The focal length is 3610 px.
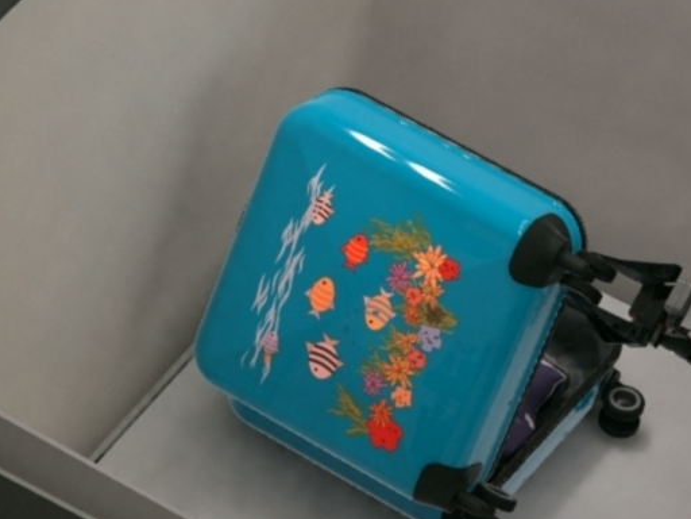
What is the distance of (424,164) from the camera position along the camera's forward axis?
4.28 m

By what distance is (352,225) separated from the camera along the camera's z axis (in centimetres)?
430.4

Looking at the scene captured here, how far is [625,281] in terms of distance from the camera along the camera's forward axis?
492.9cm

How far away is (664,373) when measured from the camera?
15.792 feet

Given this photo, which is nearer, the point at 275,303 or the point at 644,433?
the point at 275,303

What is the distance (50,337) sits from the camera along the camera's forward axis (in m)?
4.30

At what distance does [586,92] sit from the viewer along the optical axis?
4762mm

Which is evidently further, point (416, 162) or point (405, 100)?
point (405, 100)

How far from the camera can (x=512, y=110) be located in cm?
484.8

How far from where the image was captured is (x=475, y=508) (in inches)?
170.68

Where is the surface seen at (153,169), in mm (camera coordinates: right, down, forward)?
(-233, -109, 4375)

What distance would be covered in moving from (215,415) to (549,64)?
2.113 feet

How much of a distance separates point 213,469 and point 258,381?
0.706 feet

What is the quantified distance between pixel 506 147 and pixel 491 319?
67.6 cm

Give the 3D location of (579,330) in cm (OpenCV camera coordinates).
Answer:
(30.7, 9.3, 474.4)

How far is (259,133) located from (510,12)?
0.37 m

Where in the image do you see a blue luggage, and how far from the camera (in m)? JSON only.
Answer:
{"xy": [402, 235], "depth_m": 4.280}
